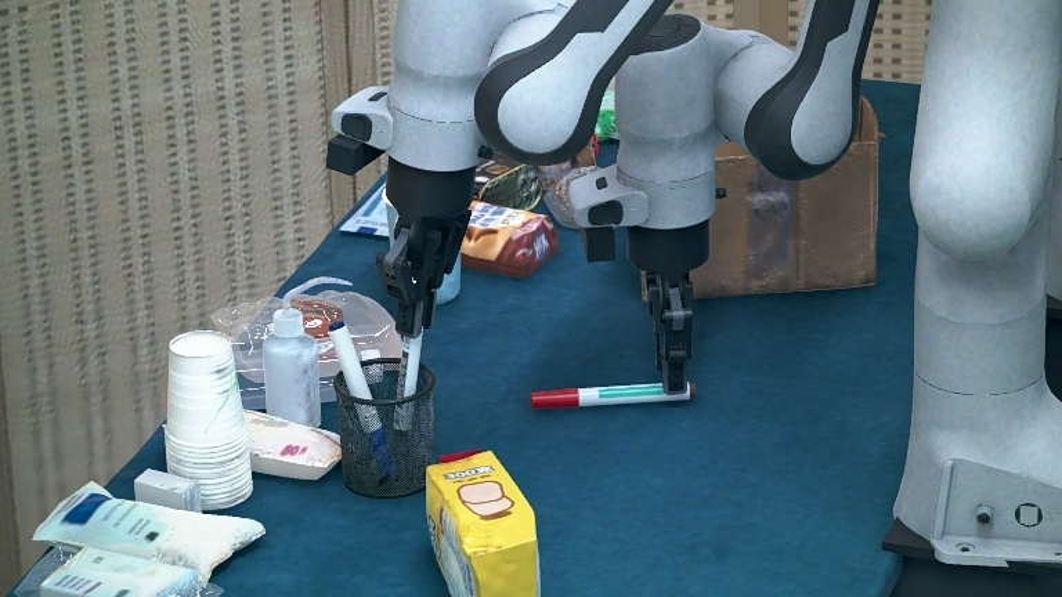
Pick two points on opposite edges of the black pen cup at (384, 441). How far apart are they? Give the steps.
True span ≈ 12.6 cm
Edges: (384, 358), (384, 498)
Apparent span = 498 − 358 = 140 px
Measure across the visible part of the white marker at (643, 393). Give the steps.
True span ≈ 10.8 cm
Edges: (579, 397), (696, 390)
Apparent span = √((696 − 579)² + (397 − 390)²) = 117 px
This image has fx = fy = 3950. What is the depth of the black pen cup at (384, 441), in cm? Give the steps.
Distance = focal length × true span / apparent span = 3950 × 12.6 / 140 = 355.5 cm
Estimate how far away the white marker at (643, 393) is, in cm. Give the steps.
Distance = focal length × true span / apparent span = 3950 × 10.8 / 117 = 364.6 cm
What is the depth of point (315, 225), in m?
4.730
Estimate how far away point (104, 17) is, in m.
4.493
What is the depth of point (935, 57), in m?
3.195
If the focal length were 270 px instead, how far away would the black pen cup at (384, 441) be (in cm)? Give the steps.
Distance = focal length × true span / apparent span = 270 × 12.6 / 140 = 24.3 cm
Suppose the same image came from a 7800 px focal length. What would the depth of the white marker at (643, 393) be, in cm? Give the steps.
Distance = focal length × true span / apparent span = 7800 × 10.8 / 117 = 720.0 cm
